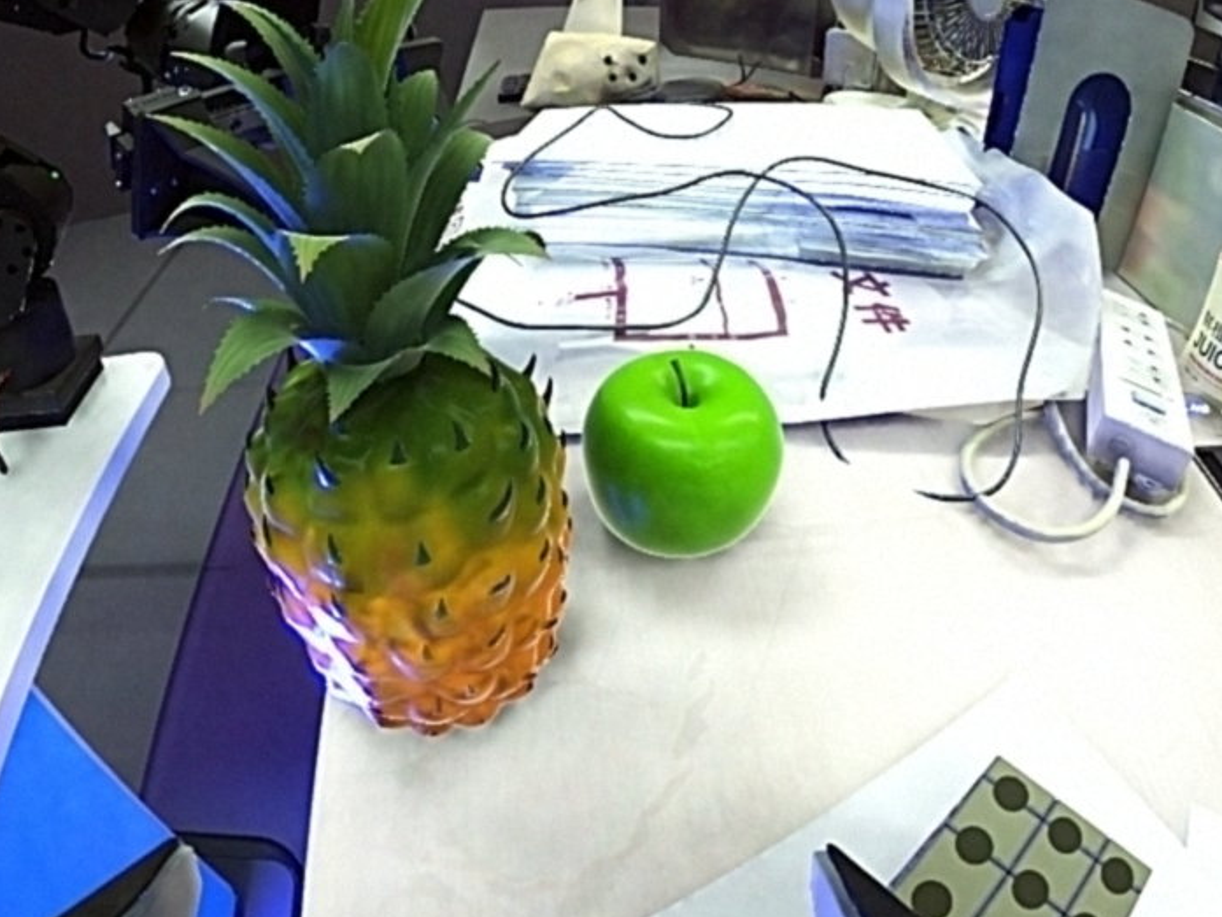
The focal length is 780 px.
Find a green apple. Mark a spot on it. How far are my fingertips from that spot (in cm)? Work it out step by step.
Where the fingertips would meet: pixel (486, 896), depth ≈ 9.6 cm
Green apple: pixel (656, 449), depth ≈ 26.5 cm
Forward = object depth − fingertip depth = 26.5 − 9.6 = 16.9 cm
Right of the fingertips ≈ 3.9 cm
Down from the fingertips ≈ -7.0 cm
Distance = √(forward² + right² + down²) = √(16.9² + 3.9² + (-7.0)²) = 18.7 cm
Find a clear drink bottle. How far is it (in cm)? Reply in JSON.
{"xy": [1214, 390], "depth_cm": 36.0}
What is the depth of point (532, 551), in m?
0.21
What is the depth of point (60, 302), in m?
0.38
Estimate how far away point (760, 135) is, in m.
0.51
